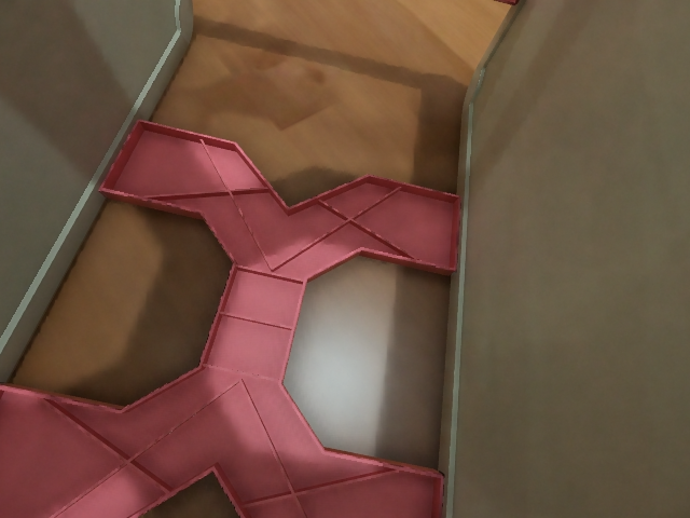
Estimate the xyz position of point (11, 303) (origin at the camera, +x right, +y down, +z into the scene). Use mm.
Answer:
(-119, 16, 111)

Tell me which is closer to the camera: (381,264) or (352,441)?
(352,441)

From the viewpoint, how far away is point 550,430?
0.078 meters

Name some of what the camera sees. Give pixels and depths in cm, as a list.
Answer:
- pink support [242,448]: 11.7 cm

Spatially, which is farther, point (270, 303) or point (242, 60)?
point (242, 60)

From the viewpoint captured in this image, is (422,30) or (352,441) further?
(422,30)

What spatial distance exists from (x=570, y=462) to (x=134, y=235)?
6.68 inches

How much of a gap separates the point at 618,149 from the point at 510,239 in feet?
0.136

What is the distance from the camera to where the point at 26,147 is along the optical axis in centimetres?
10.4

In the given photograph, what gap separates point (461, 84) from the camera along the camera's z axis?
0.671 feet

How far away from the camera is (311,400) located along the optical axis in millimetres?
129

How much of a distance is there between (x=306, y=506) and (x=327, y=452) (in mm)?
20

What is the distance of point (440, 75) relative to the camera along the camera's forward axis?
0.673 feet

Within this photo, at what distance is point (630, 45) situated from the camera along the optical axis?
8.1 cm

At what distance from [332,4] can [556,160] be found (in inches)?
7.73

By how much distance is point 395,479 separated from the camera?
0.121m

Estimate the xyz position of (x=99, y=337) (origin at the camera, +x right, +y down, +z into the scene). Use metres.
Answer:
(-0.098, 0.031, 0.126)

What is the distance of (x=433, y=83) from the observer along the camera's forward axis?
0.661 feet
